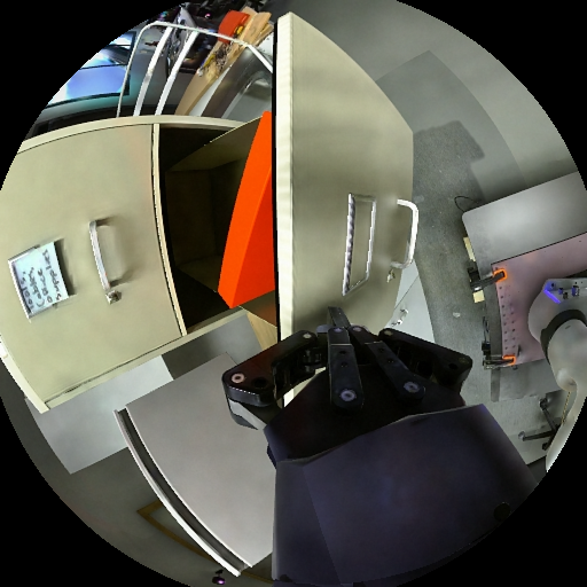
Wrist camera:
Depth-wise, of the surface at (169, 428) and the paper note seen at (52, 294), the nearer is the paper note seen at (52, 294).
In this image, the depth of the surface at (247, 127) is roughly 264 millimetres.
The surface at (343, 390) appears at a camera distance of 69 millimetres.
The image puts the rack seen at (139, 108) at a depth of 463 millimetres.
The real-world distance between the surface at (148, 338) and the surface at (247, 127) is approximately 375 millimetres.
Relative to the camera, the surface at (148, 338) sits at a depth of 288 millimetres.
